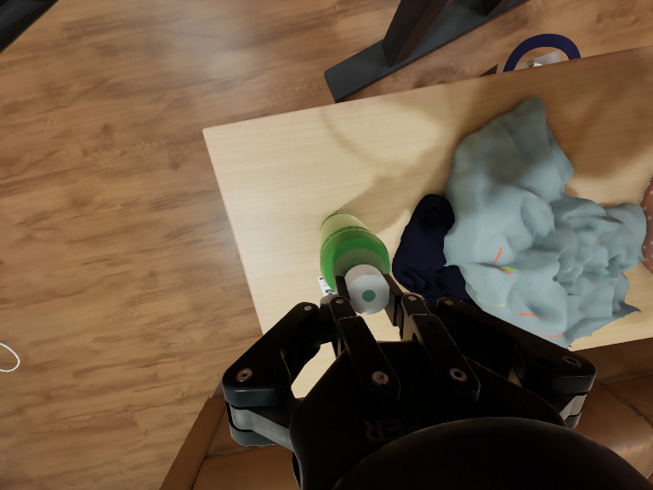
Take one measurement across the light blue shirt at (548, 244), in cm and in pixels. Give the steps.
Actual span ≈ 33.2 cm
Endpoints: (457, 145), (617, 319)
Apparent span = √((617 − 457)² + (319 − 145)²) = 236 px
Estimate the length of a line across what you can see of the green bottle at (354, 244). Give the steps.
Actual span ≈ 5.5 cm
Endpoints: (319, 256), (378, 237)
Apparent span = √((378 − 319)² + (256 − 237)²) = 62 px
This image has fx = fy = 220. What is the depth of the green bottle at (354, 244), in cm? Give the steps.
Distance = focal length × actual span / apparent span = 220 × 5.5 / 62 = 19.5 cm
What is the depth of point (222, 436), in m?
0.703
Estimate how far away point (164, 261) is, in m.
0.811
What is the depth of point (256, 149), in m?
0.312
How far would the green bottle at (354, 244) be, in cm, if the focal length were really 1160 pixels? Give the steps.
Distance = focal length × actual span / apparent span = 1160 × 5.5 / 62 = 102.9 cm
